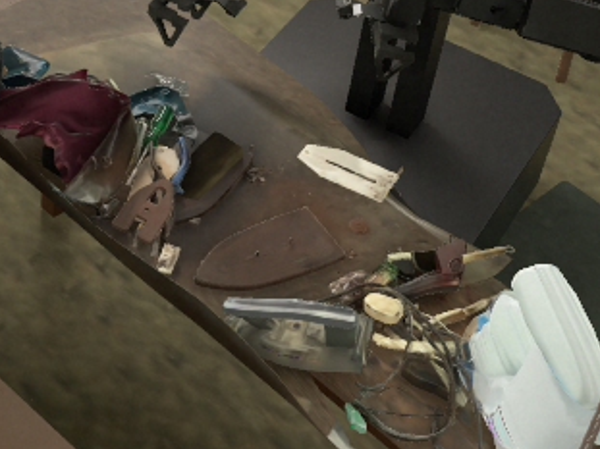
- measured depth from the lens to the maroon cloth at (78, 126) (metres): 2.51
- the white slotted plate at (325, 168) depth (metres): 2.67
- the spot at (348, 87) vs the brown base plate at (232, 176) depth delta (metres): 0.65
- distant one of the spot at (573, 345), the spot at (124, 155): spot at (124, 155)
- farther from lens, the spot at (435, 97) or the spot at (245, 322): spot at (435, 97)
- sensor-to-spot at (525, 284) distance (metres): 2.16
